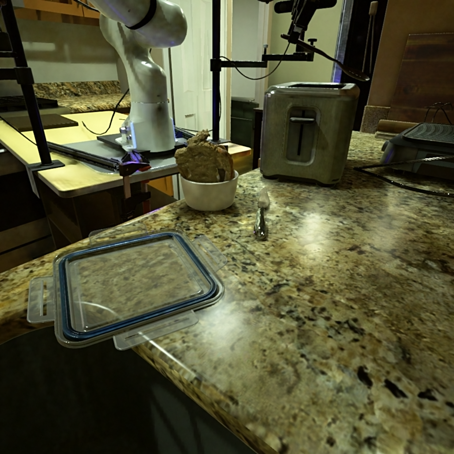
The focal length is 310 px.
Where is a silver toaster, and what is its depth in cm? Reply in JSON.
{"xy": [313, 123], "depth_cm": 62.2}
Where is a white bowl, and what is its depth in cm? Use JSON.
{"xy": [200, 192], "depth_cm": 53.2}
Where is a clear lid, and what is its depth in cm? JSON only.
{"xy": [140, 282], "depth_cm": 37.4}
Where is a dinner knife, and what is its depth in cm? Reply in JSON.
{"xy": [260, 226], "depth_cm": 49.2}
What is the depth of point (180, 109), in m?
2.48
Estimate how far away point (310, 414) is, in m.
0.24
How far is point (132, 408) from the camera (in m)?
0.42
